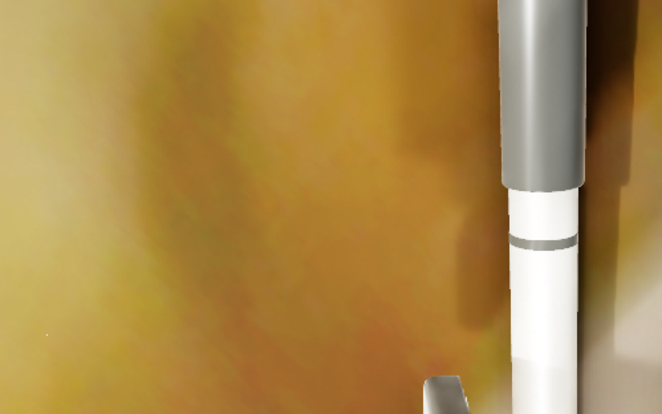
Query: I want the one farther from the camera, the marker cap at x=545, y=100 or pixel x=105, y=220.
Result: pixel x=105, y=220
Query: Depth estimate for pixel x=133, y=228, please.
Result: 185 mm
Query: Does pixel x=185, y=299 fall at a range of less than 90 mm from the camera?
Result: no
